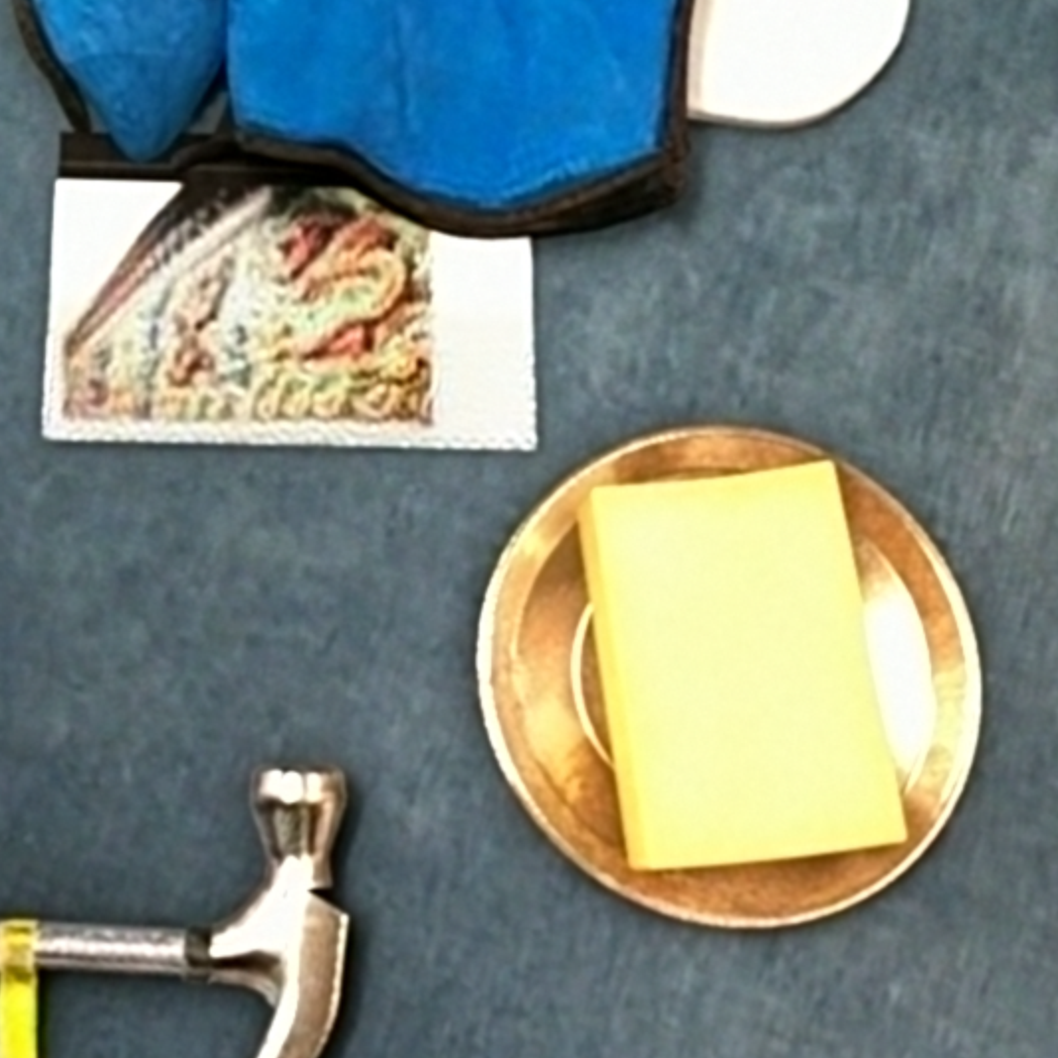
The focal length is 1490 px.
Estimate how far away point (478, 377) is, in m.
0.439
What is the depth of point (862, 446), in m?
0.442
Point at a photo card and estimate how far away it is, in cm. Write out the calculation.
Location: (290, 258)
Edge pixels: (51, 284), (530, 294)
Size in pixels = sqrt((530 - 51)^2 + (294 - 284)^2) = 479 px
Real size ≈ 14.2 cm
Depth = focal length * real size / size in pixels = 1490 * 14.2 / 479 = 44.2 cm
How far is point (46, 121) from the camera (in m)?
0.454
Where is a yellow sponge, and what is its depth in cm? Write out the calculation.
Location: (773, 583)
Edge pixels: (712, 479), (769, 859)
Size in pixels = sqrt((769 - 712)^2 + (859 - 479)^2) = 384 px
Real size ≈ 10.1 cm
Depth = focal length * real size / size in pixels = 1490 * 10.1 / 384 = 39.2 cm
